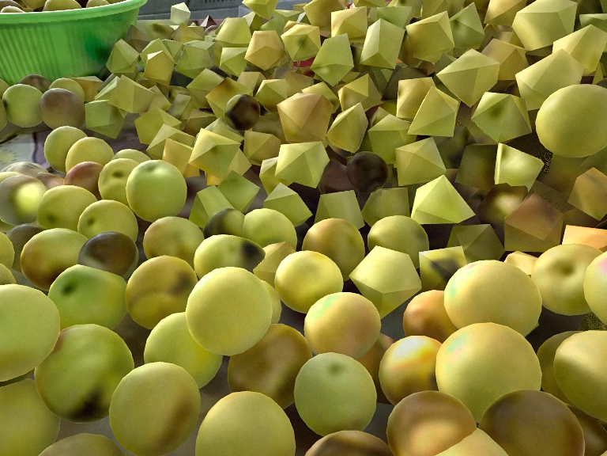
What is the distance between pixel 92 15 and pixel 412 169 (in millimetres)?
379

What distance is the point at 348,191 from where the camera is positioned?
31.6 cm

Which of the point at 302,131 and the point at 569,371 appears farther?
the point at 302,131

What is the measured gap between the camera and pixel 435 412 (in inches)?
5.74

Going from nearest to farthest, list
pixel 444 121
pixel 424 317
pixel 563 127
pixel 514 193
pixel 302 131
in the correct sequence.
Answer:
pixel 424 317 < pixel 563 127 < pixel 514 193 < pixel 444 121 < pixel 302 131

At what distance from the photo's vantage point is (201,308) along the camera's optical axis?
192mm

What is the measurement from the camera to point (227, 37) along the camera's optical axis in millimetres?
477

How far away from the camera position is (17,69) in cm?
48.9

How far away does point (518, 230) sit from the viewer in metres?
0.28

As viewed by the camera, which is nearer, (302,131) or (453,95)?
(302,131)

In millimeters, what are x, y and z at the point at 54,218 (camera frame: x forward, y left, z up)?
(291, 154, 6)

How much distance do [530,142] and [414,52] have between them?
116 mm

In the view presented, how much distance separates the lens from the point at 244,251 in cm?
25.3

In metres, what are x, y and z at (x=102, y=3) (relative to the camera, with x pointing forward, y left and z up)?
(0.509, 0.217, 0.242)

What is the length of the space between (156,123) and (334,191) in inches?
7.47

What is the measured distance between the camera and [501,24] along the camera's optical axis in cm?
38.7

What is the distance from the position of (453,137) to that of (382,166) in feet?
0.20

